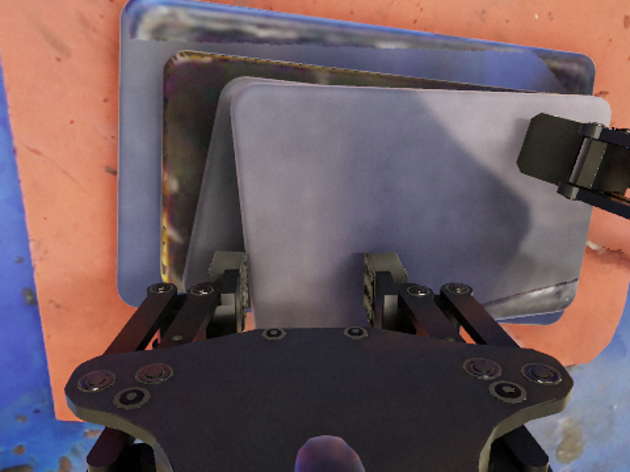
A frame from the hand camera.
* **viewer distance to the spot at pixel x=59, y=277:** 8 in
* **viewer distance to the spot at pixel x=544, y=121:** 7 in
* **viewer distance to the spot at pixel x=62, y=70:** 7 in
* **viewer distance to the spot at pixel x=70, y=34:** 7 in
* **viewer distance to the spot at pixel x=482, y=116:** 7 in
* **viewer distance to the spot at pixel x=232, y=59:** 7 in
